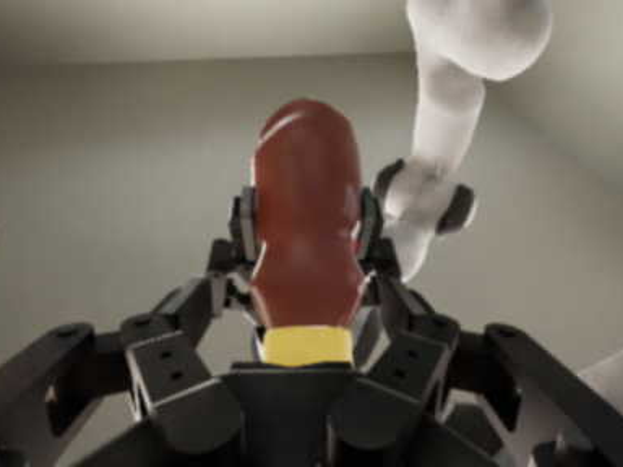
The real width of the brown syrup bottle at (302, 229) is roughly 51 millimeters.
